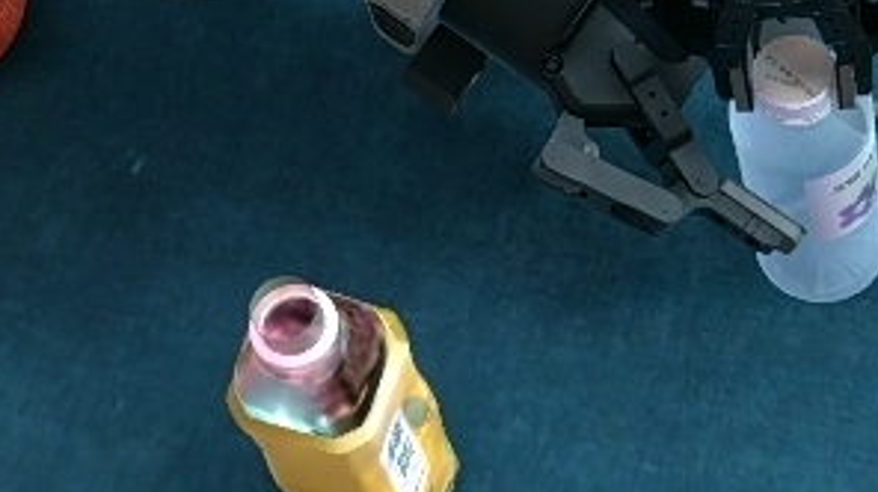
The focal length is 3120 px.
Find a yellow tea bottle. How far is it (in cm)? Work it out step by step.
Location: (339, 469)
Opposite edges: (264, 457), (420, 379)
Apparent size = √((420 − 264)² + (457 − 379)²) = 174 px
True size ≈ 6.8 cm
Distance from the camera = focal length × true size ÷ apparent size = 3120 × 6.8 ÷ 174 = 121.9 cm
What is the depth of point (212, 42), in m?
1.426
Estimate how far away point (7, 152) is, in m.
1.413
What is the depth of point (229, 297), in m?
1.361
